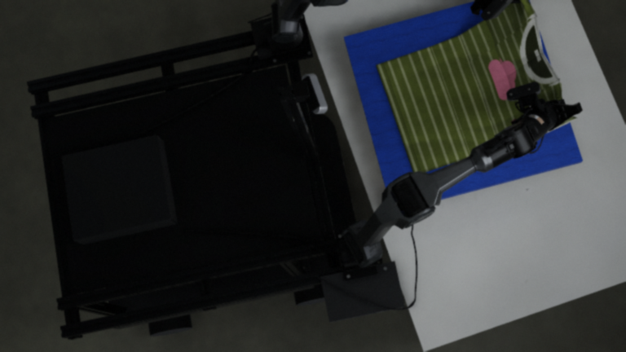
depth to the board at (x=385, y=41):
2.39 metres
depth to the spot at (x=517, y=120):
2.00 metres
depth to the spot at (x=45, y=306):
3.18 metres
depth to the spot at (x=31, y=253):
3.22 metres
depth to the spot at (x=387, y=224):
1.97 metres
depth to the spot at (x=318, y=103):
1.92 metres
